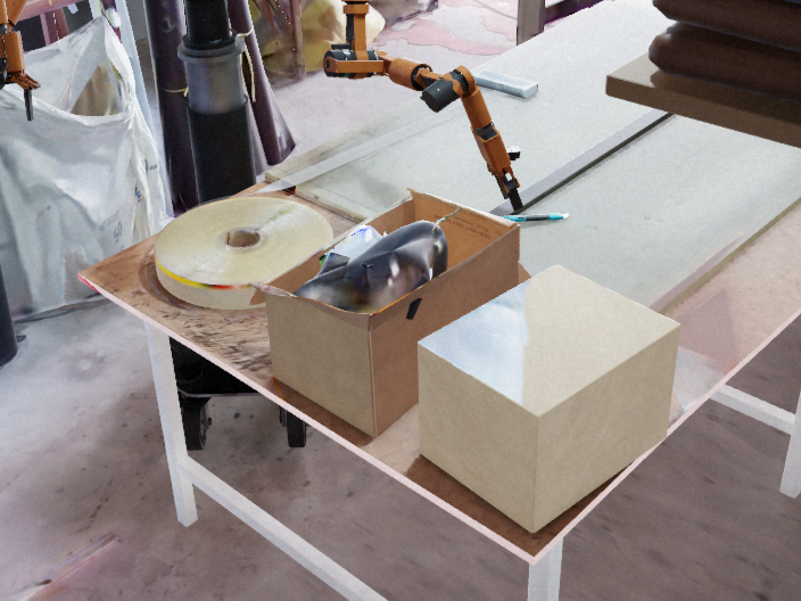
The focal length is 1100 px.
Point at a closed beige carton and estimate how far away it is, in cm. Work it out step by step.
Location: (502, 396)
Endpoints: (438, 465), (651, 309)
Apparent size = √((651 - 438)² + (465 - 309)²) = 264 px
Physical size ≈ 42.3 cm
Depth = focal length × physical size / apparent size = 1100 × 42.3 / 264 = 176.2 cm
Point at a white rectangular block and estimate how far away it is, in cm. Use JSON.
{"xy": [512, 83], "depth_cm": 301.2}
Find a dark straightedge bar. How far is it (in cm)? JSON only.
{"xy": [637, 125], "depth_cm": 275.3}
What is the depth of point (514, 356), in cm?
167.9
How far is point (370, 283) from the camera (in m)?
1.920
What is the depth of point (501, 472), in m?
1.678
